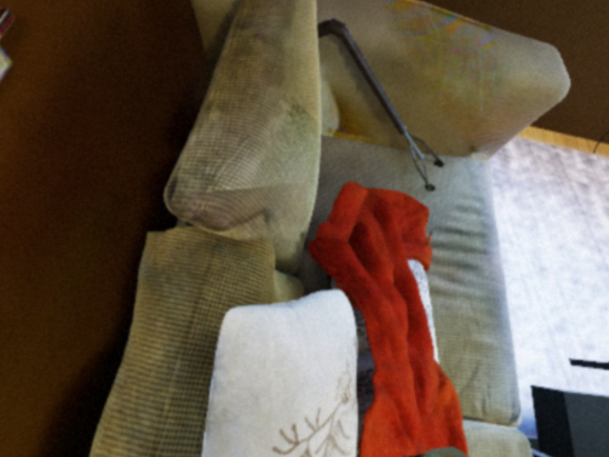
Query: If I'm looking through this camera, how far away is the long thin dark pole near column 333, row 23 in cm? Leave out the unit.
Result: 60.3
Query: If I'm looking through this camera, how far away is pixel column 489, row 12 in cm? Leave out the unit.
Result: 118.9
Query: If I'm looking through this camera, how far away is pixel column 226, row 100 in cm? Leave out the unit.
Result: 37.9
